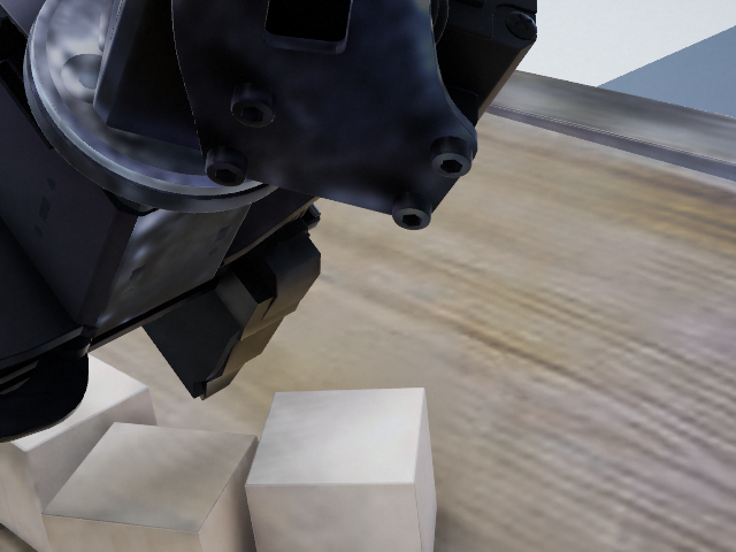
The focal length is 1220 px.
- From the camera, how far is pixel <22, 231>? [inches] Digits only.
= 7.5
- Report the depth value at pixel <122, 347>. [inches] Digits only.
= 12.6
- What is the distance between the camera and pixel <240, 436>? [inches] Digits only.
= 8.9
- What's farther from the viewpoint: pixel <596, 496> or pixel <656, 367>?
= pixel <656, 367>
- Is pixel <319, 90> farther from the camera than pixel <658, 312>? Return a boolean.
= false
